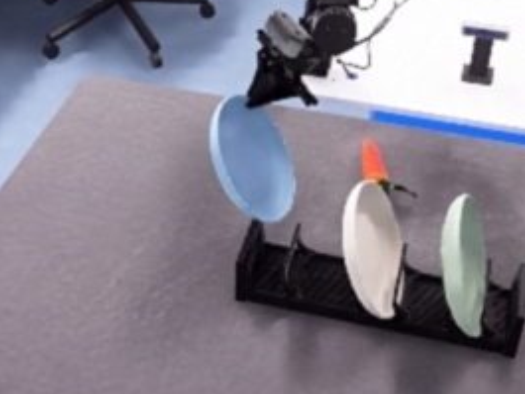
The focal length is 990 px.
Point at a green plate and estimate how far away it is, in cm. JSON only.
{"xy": [464, 240], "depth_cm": 145.4}
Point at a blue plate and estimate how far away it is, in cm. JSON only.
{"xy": [244, 149], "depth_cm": 149.2}
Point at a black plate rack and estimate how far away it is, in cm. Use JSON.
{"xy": [502, 325], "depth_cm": 141.8}
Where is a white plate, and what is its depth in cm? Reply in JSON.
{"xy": [371, 206], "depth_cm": 147.0}
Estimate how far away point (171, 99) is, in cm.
187.5
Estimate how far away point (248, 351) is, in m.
1.400
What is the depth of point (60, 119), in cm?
182.9
